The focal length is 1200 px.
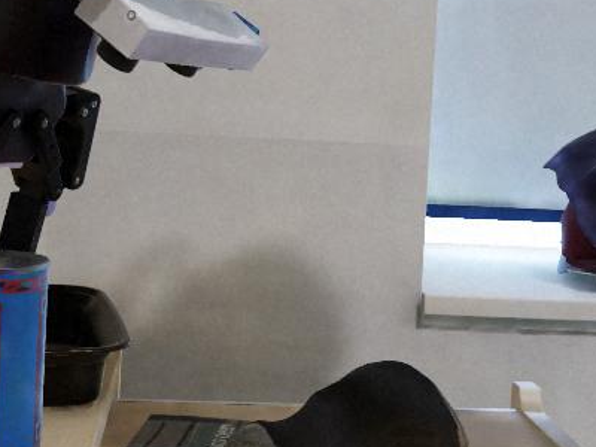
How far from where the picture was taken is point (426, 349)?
1.074 meters

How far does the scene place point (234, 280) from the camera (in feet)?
3.484

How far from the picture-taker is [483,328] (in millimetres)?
1074

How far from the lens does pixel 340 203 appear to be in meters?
1.058

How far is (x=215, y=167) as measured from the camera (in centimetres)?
105.1

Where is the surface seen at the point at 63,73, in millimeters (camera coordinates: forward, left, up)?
(610, 119, 76)

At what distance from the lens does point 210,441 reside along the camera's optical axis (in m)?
0.838

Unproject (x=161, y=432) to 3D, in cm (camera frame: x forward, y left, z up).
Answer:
(85.5, 9.5, -14.7)

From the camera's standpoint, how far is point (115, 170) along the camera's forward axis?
1048 millimetres

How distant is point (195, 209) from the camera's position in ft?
3.458

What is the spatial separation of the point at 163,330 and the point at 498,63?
0.575m

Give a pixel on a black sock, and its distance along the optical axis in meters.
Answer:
[410, 428], 0.768 meters
